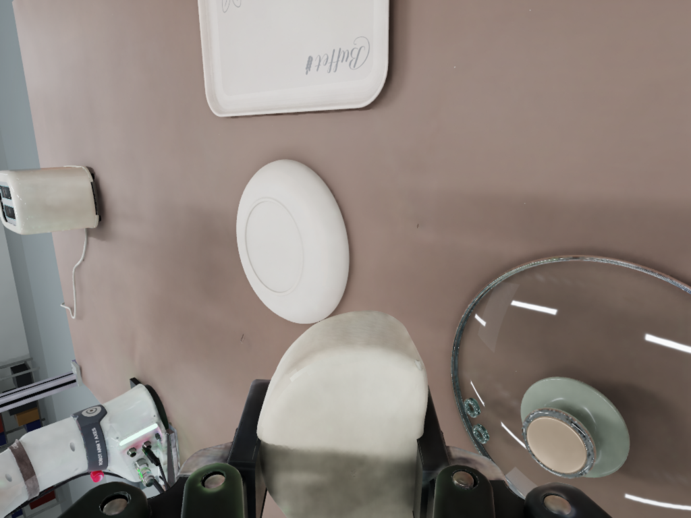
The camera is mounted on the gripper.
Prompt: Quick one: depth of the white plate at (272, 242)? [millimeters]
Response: Its depth is about 533 mm.

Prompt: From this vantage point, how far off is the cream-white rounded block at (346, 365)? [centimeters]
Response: The depth is 11 cm.

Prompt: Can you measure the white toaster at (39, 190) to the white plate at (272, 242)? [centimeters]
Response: The distance is about 68 cm.

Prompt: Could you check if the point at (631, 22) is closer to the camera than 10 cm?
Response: no

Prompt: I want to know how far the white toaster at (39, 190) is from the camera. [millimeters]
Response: Maybe 932 mm.

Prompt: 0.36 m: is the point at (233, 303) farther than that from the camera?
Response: yes

